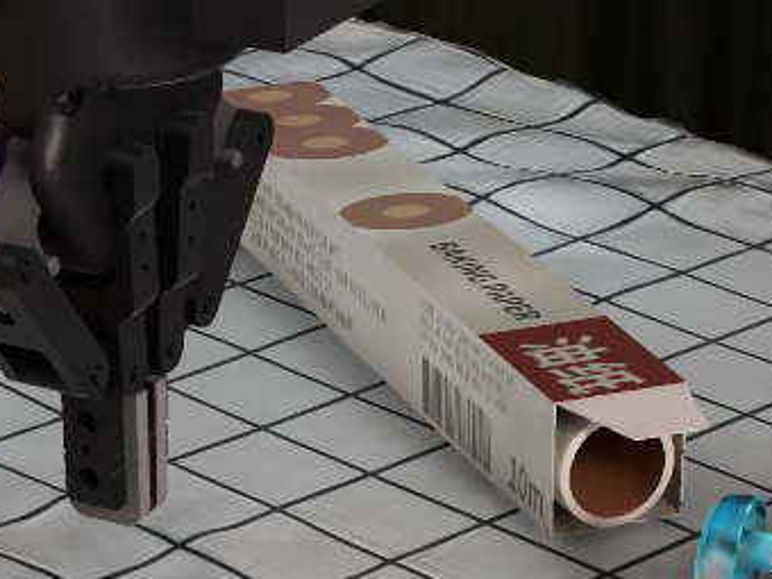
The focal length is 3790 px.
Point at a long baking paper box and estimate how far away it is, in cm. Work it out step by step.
Location: (502, 366)
Edge pixels: (387, 381), (506, 236)
Size in pixels = sqrt((506 - 387)^2 + (381 - 236)^2) = 188 px
Real size: about 5.8 cm
Depth = focal length * real size / size in pixels = 3790 * 5.8 / 188 = 116.9 cm
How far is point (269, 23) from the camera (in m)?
0.856
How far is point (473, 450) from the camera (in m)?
1.128
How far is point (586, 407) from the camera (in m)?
1.065
